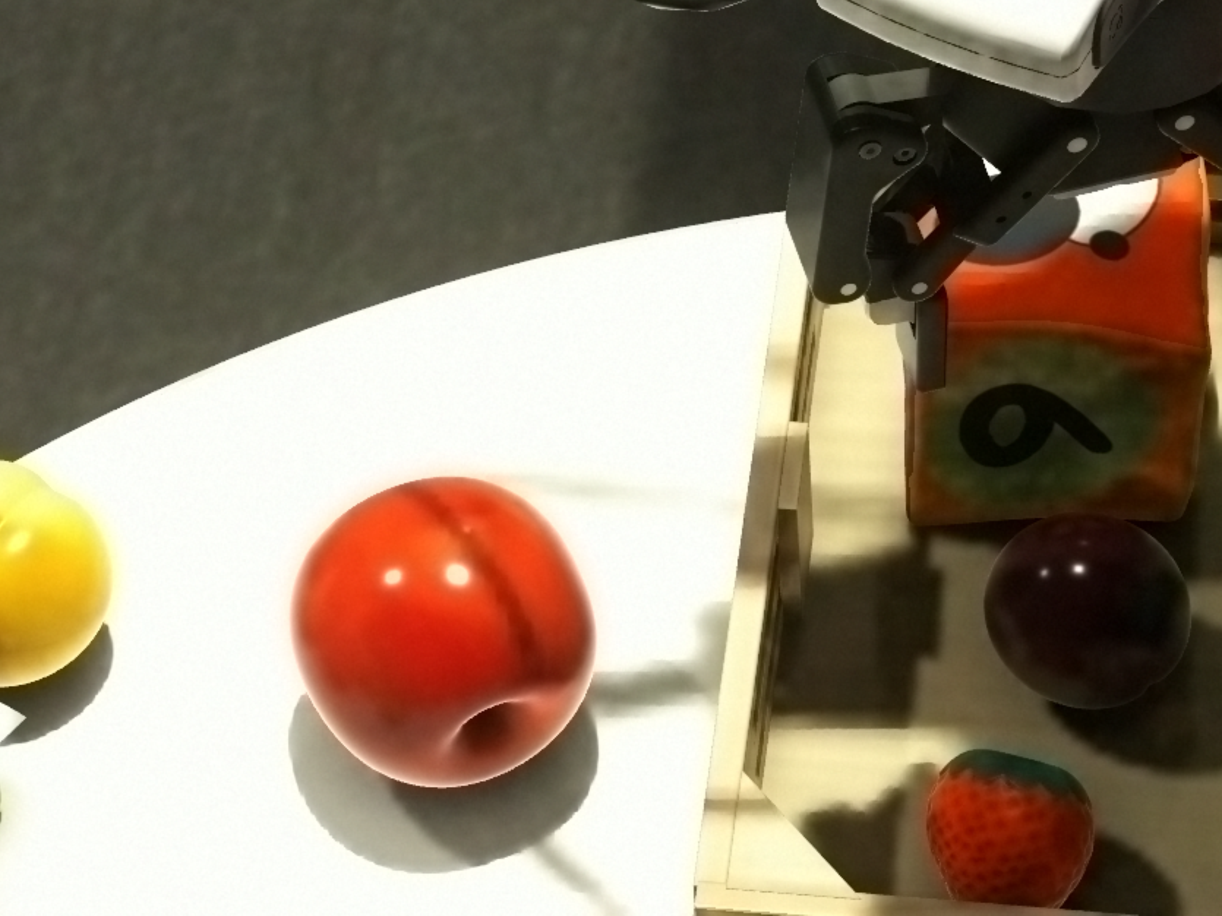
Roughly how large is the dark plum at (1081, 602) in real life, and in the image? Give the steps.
True size ≈ 5.2 cm
Edges: (1025, 526), (1145, 689)
Apparent size = √((1145 - 1025)² + (689 - 526)²) = 202 px
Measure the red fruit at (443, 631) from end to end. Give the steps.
True size ≈ 8.0 cm
Edges: (375, 494), (512, 768)
Apparent size = √((512 - 375)² + (768 - 494)²) = 306 px
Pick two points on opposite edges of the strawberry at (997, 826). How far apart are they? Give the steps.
True size ≈ 4.2 cm
Edges: (926, 821), (1094, 835)
Apparent size = √((1094 - 926)² + (835 - 821)²) = 169 px
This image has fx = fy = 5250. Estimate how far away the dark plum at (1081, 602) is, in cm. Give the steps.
Depth = focal length · true size / apparent size = 5250 · 5.2 / 202 = 135.1 cm
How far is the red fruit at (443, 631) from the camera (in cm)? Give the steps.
Depth = focal length · true size / apparent size = 5250 · 8.0 / 306 = 137.3 cm
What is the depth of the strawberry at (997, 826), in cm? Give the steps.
Depth = focal length · true size / apparent size = 5250 · 4.2 / 169 = 130.5 cm
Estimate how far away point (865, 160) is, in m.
1.204
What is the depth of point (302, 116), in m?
2.556
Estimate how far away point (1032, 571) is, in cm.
135.3
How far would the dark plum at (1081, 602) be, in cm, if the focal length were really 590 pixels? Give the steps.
Depth = focal length · true size / apparent size = 590 · 5.2 / 202 = 15.2 cm
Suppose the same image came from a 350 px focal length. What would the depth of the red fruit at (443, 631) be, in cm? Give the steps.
Depth = focal length · true size / apparent size = 350 · 8.0 / 306 = 9.2 cm
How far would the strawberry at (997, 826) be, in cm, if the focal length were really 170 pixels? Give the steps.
Depth = focal length · true size / apparent size = 170 · 4.2 / 169 = 4.2 cm
